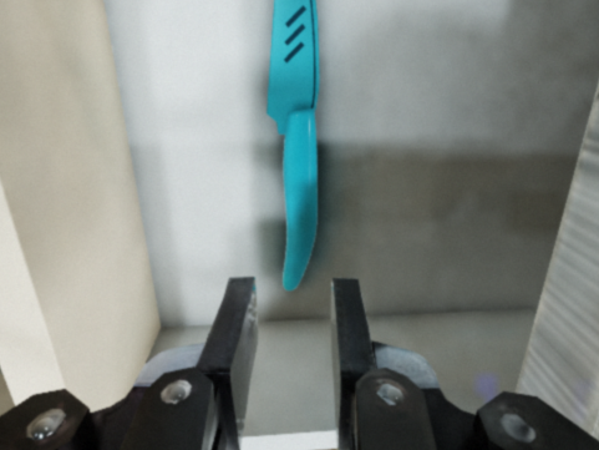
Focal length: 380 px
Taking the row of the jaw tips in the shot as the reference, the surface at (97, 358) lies below it.
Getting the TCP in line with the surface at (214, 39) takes 4.1 cm to the left and 7.9 cm up.
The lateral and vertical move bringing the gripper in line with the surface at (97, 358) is 8.5 cm to the left and 5.0 cm down.
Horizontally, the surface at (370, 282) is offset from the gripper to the right.
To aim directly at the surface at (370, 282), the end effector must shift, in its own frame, down.
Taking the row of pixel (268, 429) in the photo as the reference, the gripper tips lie above it.
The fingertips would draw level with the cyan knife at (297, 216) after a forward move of 10.0 cm.
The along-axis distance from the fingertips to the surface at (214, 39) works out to 10.8 cm.
